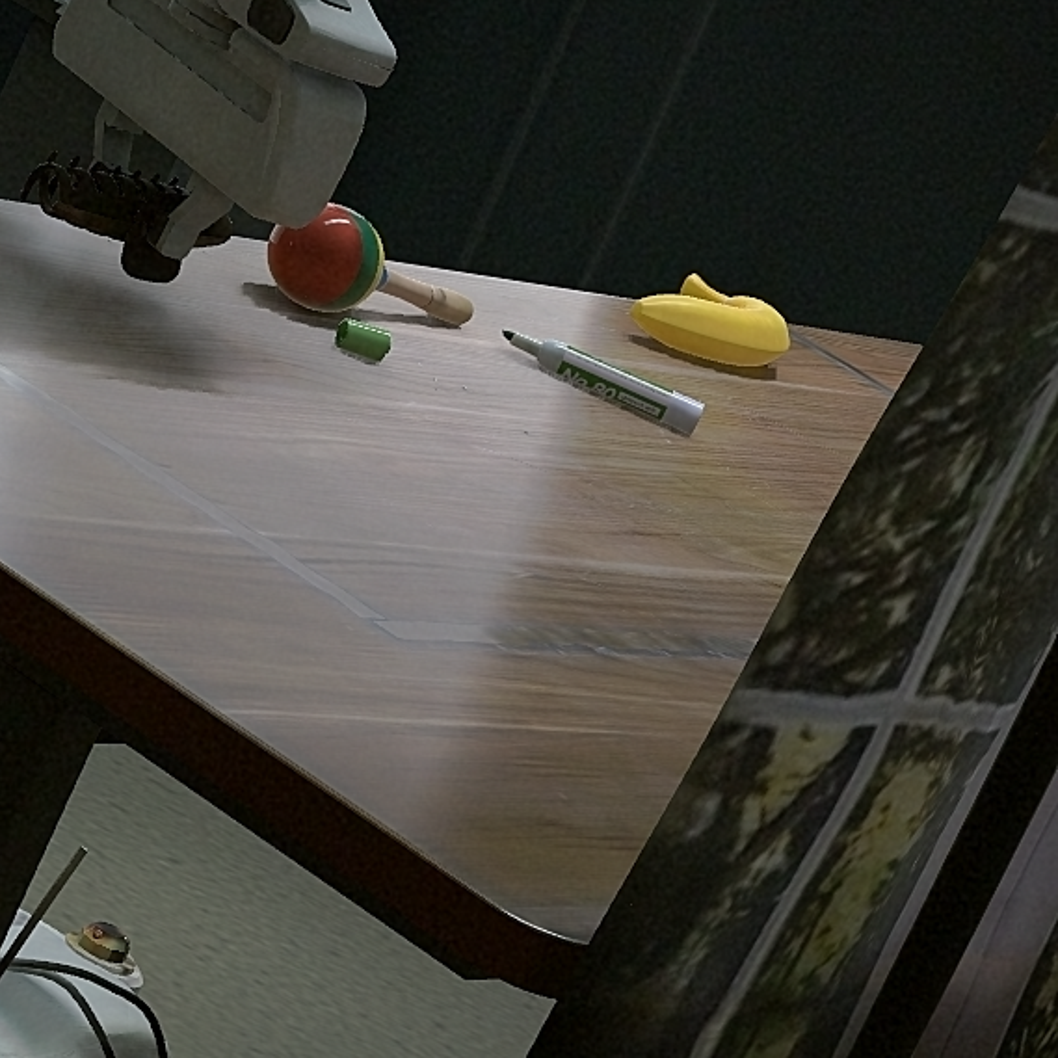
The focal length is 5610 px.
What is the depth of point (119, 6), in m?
2.79
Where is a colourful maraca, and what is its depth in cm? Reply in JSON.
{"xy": [307, 270], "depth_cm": 291.4}
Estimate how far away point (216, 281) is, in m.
2.92
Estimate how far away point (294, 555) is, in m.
2.46
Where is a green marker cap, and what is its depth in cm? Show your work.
Location: (365, 343)
Opposite edges: (336, 332), (390, 348)
Span in the image = √((390 − 336)² + (348 − 332)²) = 56 px
Physical span ≈ 3.0 cm
Distance from the camera = focal length × physical span ÷ span in the image = 5610 × 3.0 ÷ 56 = 300.5 cm
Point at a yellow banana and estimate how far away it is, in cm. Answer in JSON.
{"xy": [718, 318], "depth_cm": 327.5}
